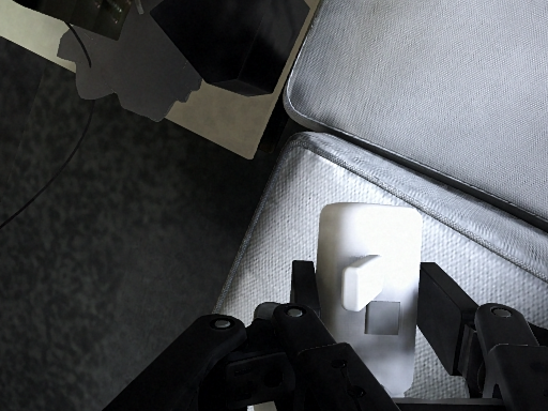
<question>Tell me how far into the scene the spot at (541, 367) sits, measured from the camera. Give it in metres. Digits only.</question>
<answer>0.090</answer>
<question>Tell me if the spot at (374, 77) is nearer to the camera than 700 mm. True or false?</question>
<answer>true</answer>
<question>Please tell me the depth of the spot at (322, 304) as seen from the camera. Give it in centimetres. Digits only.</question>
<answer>14.9</answer>
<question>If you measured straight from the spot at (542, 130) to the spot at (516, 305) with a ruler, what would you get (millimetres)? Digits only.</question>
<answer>139</answer>
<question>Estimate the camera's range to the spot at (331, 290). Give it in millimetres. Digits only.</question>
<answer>146</answer>
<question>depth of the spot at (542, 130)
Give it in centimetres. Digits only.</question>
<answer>33.7</answer>
